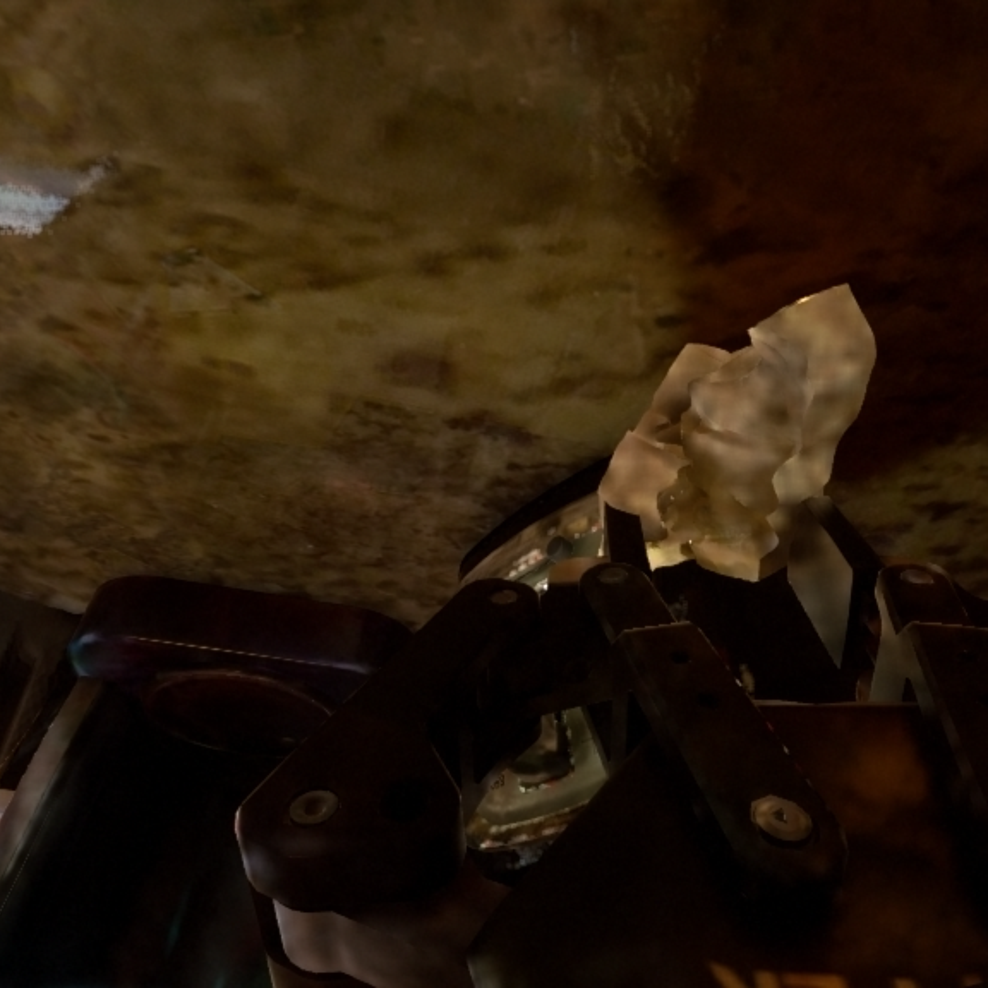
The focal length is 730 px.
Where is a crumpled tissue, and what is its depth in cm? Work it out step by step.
Location: (686, 477)
Edges: (662, 382), (831, 469)
Span in the image = √((831 − 662)² + (469 − 382)²) = 190 px
Actual span ≈ 4.3 cm
Depth = focal length × actual span / span in the image = 730 × 4.3 / 190 = 16.5 cm
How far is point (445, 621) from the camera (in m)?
0.111
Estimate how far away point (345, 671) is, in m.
0.427
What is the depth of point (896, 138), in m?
0.236
